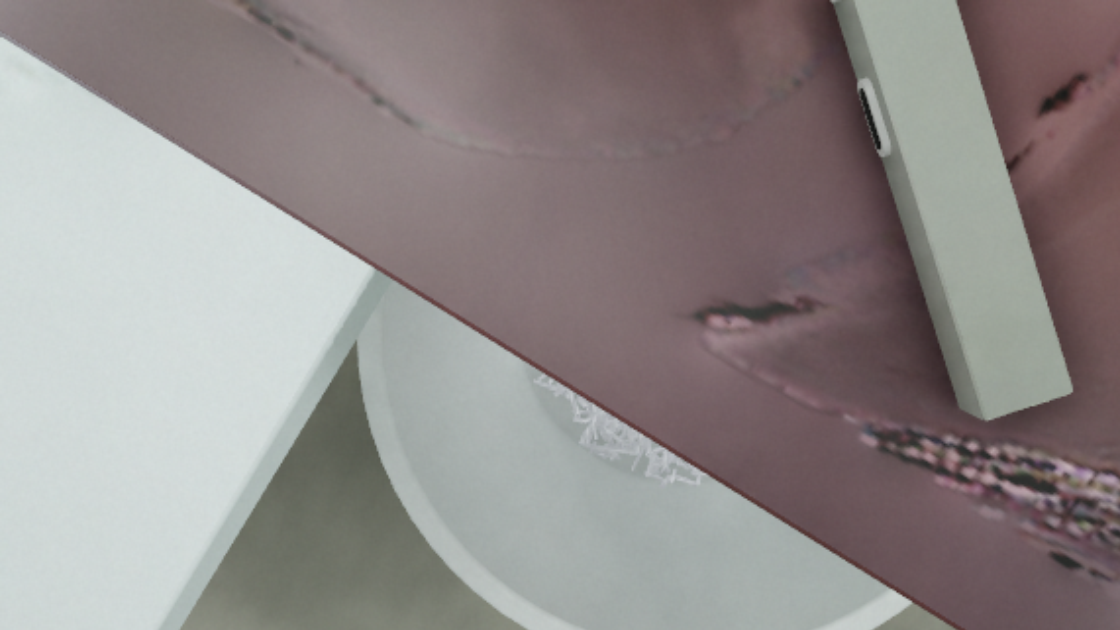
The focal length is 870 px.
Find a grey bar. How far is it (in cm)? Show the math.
Location: (954, 146)
Edges: (898, 214), (1009, 180)
Span in pixels = sqrt((1009 - 898)^2 + (214 - 180)^2) = 116 px
Physical span ≈ 1.8 cm
Depth = focal length * physical span / span in pixels = 870 * 1.8 / 116 = 13.5 cm
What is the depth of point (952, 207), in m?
0.136
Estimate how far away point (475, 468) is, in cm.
65.6
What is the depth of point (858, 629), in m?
0.552
